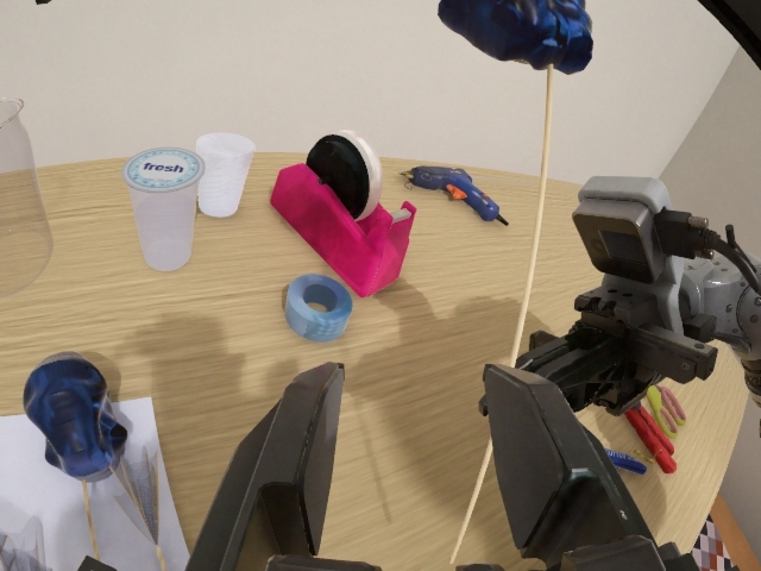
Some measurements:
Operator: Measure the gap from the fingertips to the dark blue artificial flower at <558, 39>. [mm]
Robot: About 133 mm
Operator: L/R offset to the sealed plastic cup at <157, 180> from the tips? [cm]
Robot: 18.7 cm left
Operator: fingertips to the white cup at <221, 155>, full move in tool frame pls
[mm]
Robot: 171 mm left, then 61 mm up, then 245 mm forward
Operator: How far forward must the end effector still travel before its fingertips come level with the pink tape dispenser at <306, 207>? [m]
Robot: About 0.291 m
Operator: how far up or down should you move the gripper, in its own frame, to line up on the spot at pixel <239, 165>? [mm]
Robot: 49 mm up
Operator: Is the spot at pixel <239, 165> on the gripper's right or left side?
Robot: Left
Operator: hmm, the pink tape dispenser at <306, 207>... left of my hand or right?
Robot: Left
